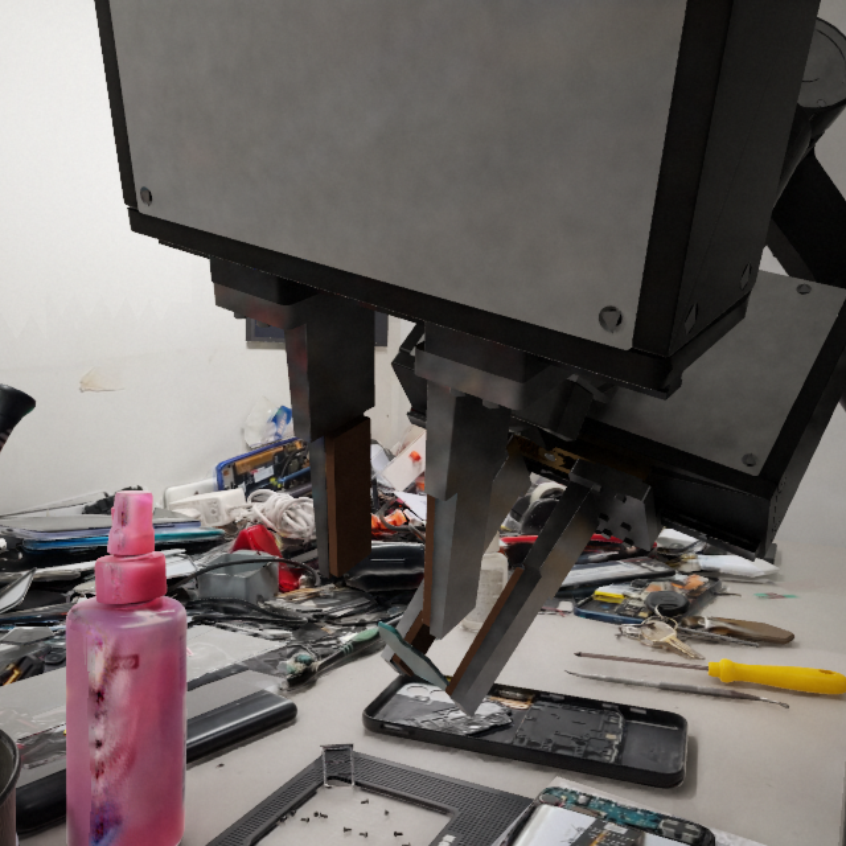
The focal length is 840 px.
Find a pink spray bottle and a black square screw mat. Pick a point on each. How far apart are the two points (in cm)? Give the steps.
Pink spray bottle: at (148, 715), depth ≈ 33.4 cm
Black square screw mat: at (479, 805), depth ≈ 38.6 cm
Offset in the image plane ≈ 14.8 cm
Depth offset = 38.6 − 33.4 = 5.2 cm
Distance = √(offset in the image plane² + depth offset²) = √(14.8² + 5.2²) = 15.7 cm
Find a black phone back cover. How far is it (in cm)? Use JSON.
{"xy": [658, 750], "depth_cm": 44.7}
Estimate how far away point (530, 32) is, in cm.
12.8
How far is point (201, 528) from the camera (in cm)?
75.2
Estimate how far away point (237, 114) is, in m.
0.174
